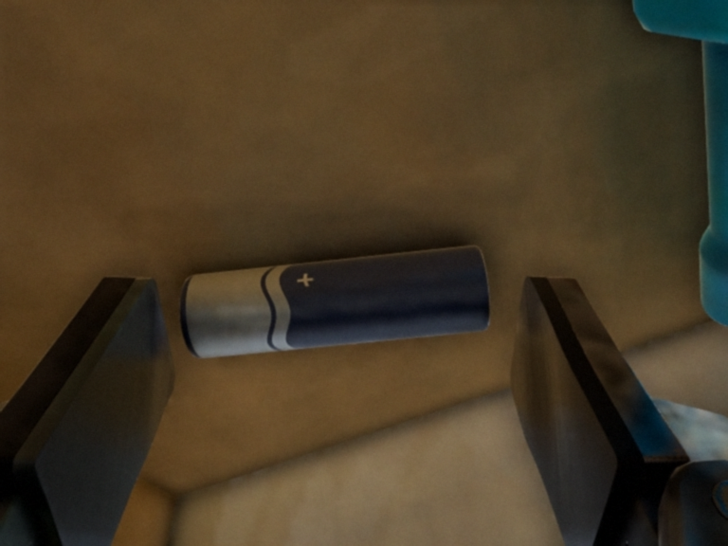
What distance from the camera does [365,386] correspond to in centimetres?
12.7

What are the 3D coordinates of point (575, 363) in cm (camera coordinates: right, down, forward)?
(2.5, 1.1, 6.9)

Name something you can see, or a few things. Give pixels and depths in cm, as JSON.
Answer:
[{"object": "large battery", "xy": [284, 320], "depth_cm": 9.1}]

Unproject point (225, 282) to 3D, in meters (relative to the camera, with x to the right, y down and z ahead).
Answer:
(-0.022, 0.002, 0.094)

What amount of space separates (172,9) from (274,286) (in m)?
0.041

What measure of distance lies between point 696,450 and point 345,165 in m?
0.057

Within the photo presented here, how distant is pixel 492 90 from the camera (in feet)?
0.263

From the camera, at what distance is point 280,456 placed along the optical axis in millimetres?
146

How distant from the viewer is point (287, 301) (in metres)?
0.091

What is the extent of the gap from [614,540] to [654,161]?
55 millimetres

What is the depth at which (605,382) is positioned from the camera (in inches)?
2.60

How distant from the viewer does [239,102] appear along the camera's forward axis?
80mm

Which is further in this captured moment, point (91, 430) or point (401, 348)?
point (401, 348)

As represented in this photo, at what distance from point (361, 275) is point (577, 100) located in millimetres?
40

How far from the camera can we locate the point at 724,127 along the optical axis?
7.0 centimetres

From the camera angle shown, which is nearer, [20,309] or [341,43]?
[341,43]

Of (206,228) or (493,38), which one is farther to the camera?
(206,228)

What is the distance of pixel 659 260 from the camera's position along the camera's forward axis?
103mm
